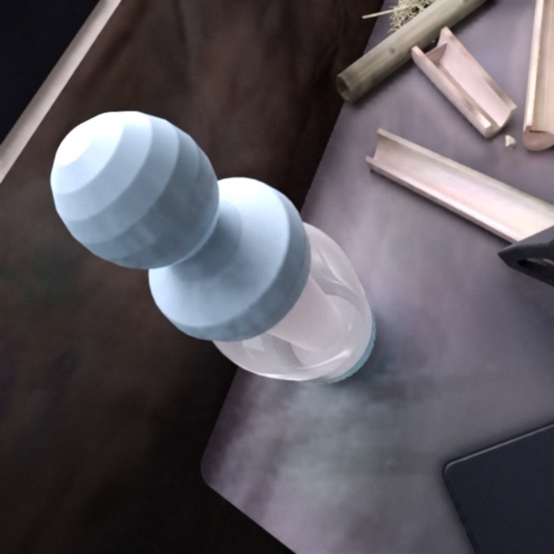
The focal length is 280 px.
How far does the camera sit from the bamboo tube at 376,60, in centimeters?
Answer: Somewhere near 29.6 cm.
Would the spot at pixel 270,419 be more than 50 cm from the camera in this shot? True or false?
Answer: False
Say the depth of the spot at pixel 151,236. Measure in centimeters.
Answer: Depth: 6.2 cm.
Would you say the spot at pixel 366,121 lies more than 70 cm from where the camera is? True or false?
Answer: False
